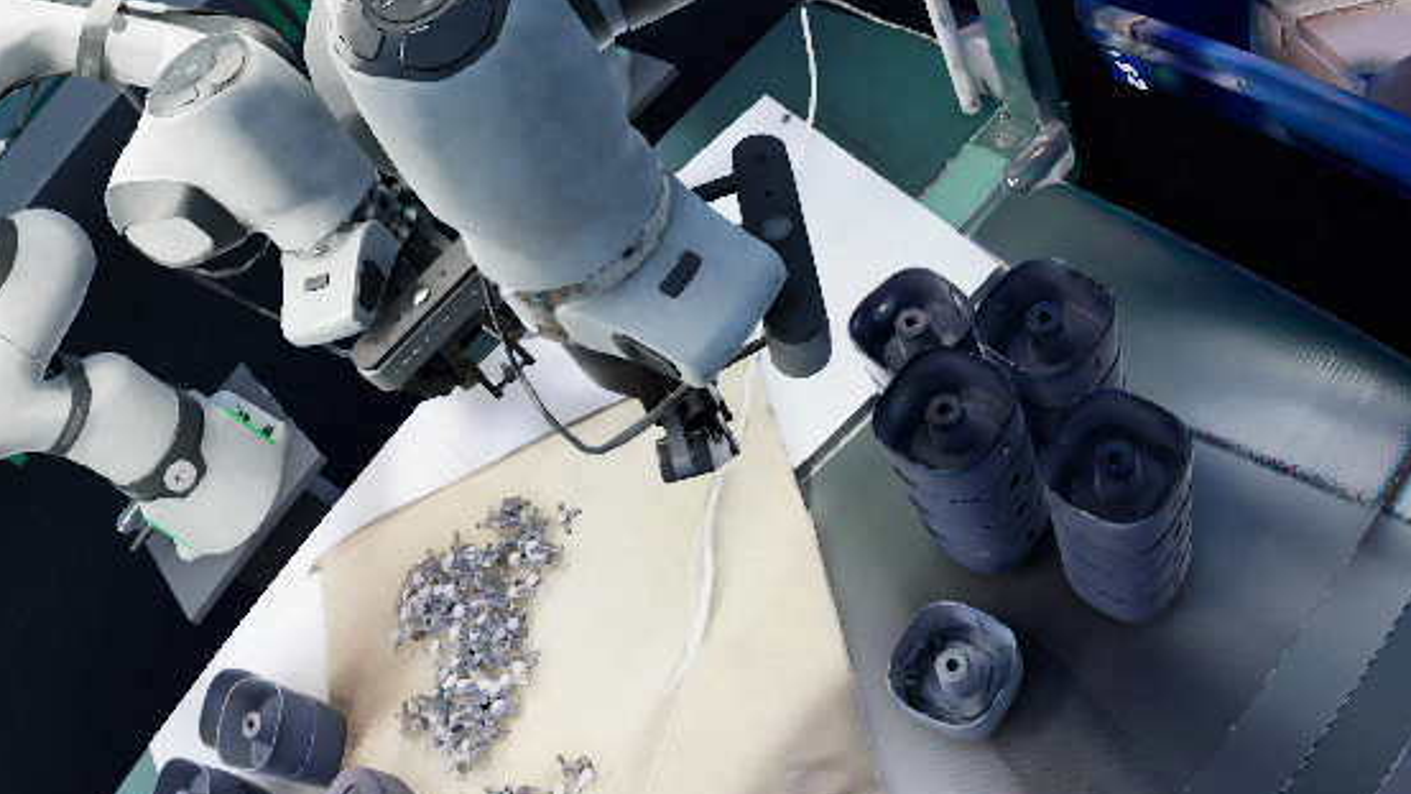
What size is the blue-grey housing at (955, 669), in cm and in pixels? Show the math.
Actual span ≈ 8.7 cm
Edge pixels: (899, 641), (1012, 697)
Span in pixels = sqrt((1012 - 899)^2 + (697 - 641)^2) = 126 px
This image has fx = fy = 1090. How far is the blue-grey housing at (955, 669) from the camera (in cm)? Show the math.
Distance = focal length * actual span / span in pixels = 1090 * 8.7 / 126 = 75.3 cm
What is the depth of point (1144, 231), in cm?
83.4
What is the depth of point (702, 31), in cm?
230.4
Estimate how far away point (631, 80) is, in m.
1.111
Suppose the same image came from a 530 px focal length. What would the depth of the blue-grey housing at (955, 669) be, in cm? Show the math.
Distance = focal length * actual span / span in pixels = 530 * 8.7 / 126 = 36.6 cm
